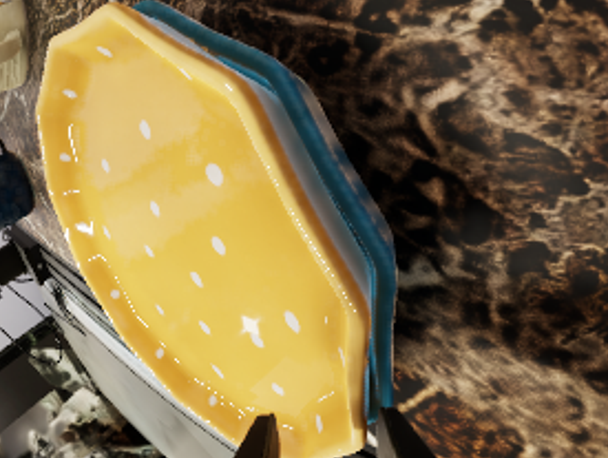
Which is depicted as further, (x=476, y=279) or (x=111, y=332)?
(x=111, y=332)

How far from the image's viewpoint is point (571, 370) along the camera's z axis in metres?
0.092

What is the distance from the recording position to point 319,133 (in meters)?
0.083

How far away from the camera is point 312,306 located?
0.351 feet

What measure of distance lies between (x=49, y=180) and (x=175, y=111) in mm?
122

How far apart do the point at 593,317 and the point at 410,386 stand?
3.06 inches

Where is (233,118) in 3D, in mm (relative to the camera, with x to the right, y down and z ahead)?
(-17, -27, 93)

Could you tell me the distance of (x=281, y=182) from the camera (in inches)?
2.87

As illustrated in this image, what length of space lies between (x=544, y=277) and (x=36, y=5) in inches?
12.84

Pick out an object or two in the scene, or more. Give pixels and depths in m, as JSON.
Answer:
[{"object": "yellow dotted plate", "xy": [211, 242], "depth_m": 0.127}]

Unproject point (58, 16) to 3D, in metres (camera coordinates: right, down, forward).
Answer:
(-0.151, -0.136, 0.188)

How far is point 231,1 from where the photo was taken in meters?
0.112

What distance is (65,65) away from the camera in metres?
0.124

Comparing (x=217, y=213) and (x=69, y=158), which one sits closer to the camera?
(x=217, y=213)

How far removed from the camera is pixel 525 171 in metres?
0.082

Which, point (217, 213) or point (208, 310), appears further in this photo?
point (208, 310)

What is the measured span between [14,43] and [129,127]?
183 millimetres

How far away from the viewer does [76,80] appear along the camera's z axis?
0.132 meters
